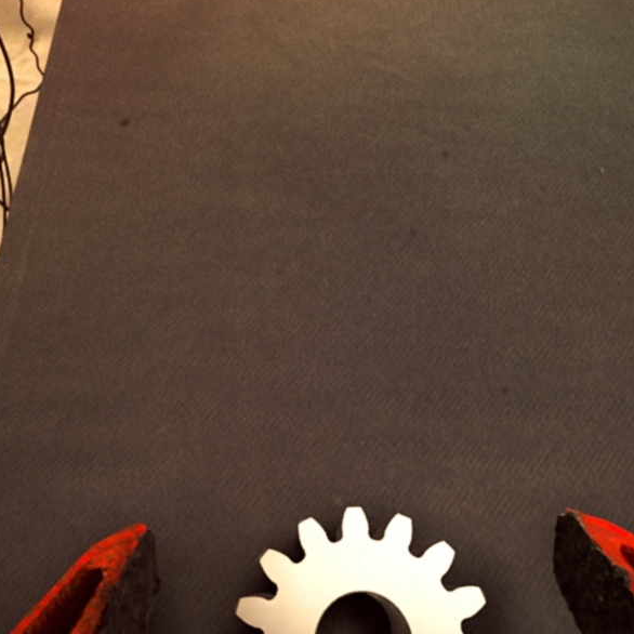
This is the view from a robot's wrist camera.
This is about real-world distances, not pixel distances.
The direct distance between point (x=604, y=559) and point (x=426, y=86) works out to 5.5 inches.
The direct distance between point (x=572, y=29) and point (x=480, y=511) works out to 5.9 inches.
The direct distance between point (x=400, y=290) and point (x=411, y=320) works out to 0.3 inches.
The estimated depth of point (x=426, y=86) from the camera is 6.8 inches.
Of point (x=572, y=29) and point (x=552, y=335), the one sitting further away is point (x=572, y=29).
